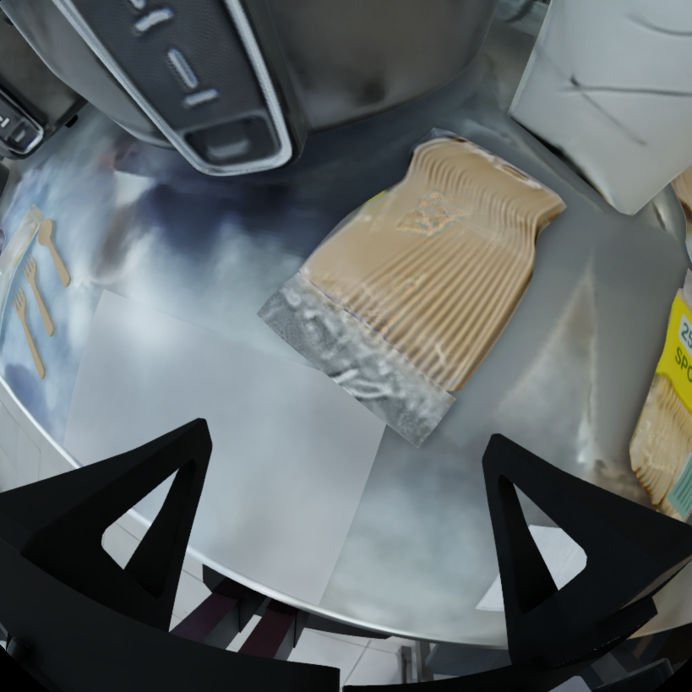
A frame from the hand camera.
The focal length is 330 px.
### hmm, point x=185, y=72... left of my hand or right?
For point x=185, y=72, it's left.

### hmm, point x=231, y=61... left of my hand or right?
For point x=231, y=61, it's left.

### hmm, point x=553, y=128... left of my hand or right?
For point x=553, y=128, it's right.

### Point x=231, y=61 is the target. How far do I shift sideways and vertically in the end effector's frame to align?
You'd move 1.9 inches left and 5.5 inches up.

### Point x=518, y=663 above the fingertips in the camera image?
No.

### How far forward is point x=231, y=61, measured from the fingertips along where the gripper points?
2.1 inches in the pointing direction.

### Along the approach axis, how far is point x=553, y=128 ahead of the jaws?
5.2 inches from the fingertips.

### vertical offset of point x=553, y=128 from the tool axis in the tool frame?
Go 5.4 inches up.

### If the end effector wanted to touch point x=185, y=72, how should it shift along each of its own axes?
It's 2.8 inches left, 5.5 inches up and 2.1 inches forward.

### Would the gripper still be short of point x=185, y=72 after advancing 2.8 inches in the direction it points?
No

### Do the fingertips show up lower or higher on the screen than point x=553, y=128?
In the image, the fingertips appear lower than point x=553, y=128.

